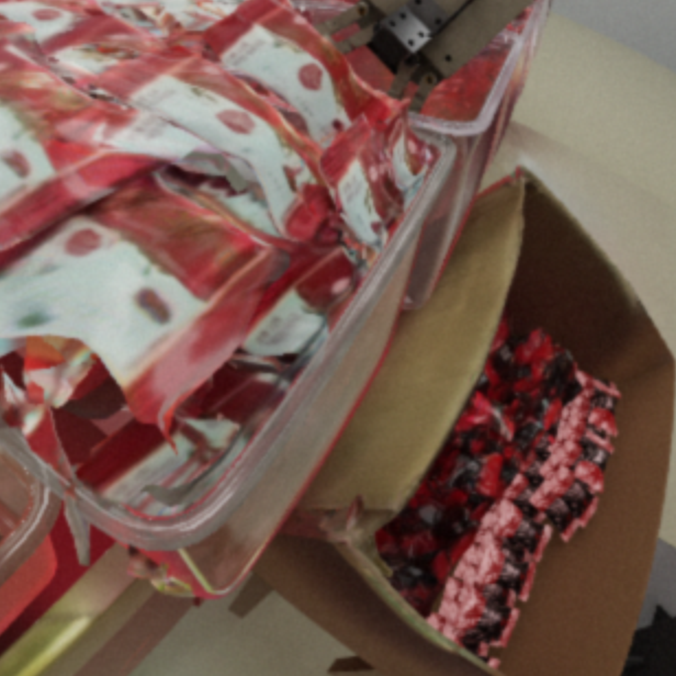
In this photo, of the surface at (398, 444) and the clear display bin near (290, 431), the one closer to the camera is the clear display bin near (290, 431).
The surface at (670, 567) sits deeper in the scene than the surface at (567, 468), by 227 millimetres.
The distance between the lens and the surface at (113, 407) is 111 millimetres.
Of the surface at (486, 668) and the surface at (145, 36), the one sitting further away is the surface at (486, 668).
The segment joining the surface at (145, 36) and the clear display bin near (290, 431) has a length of 138 millimetres.
